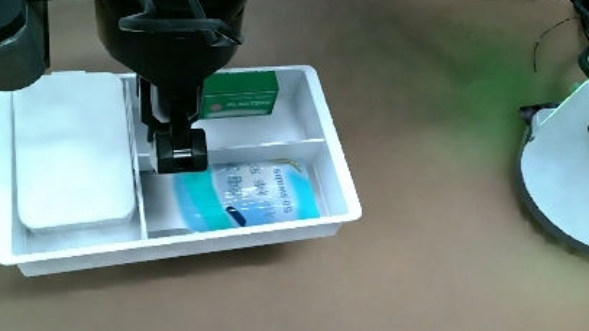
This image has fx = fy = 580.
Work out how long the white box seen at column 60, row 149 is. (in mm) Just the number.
113
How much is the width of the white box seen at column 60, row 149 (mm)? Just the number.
72
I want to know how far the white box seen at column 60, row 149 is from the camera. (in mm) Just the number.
390
